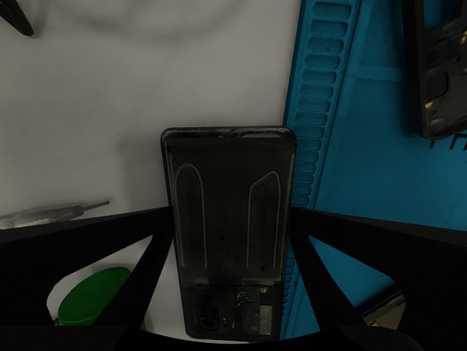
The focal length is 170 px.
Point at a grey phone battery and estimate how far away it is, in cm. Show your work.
Pixel: (214, 221)
Edge pixels: (173, 215), (290, 214)
Size in the image = √((290 − 173)² + (215 − 214)²) = 117 px
Real size ≈ 6.2 cm
Distance from the camera = focal length × real size / size in the image = 170 × 6.2 / 117 = 9.0 cm
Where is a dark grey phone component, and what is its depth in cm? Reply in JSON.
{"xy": [246, 297], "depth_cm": 11.0}
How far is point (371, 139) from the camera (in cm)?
8.7
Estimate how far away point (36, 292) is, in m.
0.030
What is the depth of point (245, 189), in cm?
8.3
